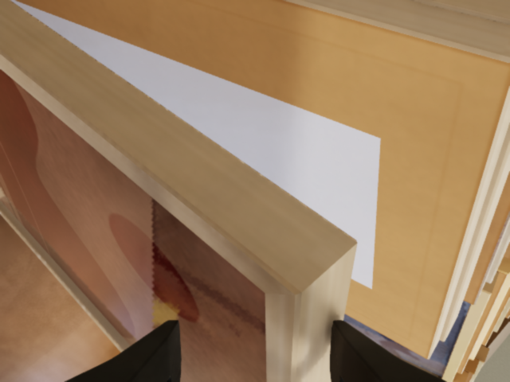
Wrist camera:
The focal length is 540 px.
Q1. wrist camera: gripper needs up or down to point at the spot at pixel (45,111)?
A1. up

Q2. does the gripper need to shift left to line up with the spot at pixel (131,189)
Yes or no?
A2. yes

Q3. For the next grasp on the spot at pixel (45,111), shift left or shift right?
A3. left

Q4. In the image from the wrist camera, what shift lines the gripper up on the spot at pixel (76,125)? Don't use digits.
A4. left by two inches, then up by two inches

